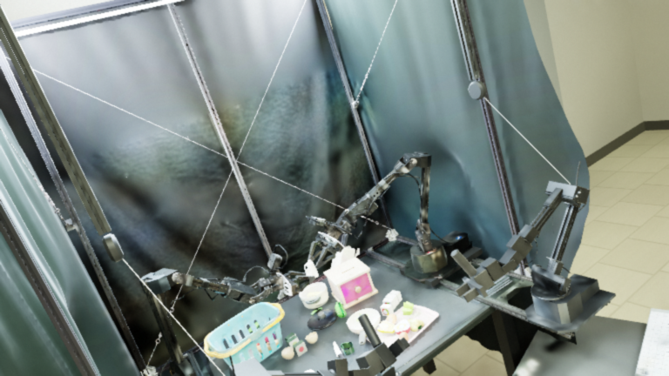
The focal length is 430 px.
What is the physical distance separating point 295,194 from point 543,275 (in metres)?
1.016

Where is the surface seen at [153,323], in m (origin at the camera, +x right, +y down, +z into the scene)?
(-0.678, 0.508, 1.604)

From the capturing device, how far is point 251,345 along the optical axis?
4.667ft

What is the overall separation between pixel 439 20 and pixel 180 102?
3.136ft

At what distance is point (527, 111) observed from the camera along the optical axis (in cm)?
124.1

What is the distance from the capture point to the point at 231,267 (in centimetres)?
173.1

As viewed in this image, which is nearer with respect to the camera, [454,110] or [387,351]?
[387,351]

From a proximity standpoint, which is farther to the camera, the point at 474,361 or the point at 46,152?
the point at 474,361

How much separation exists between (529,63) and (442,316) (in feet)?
2.663

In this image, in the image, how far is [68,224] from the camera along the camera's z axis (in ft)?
4.598

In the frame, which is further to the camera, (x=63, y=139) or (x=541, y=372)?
(x=541, y=372)

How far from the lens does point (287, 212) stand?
1829 millimetres

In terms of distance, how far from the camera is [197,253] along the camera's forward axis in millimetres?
1661

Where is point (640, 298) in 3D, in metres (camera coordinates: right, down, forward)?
(1.617, 0.582, 2.261)

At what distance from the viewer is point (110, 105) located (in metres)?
1.482

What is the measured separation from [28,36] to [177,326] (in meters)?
1.116

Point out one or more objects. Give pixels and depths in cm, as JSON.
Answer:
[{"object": "wooden box", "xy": [343, 286], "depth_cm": 161.2}, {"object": "light blue basket", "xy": [228, 330], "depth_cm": 153.7}]

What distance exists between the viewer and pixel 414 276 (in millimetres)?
1610
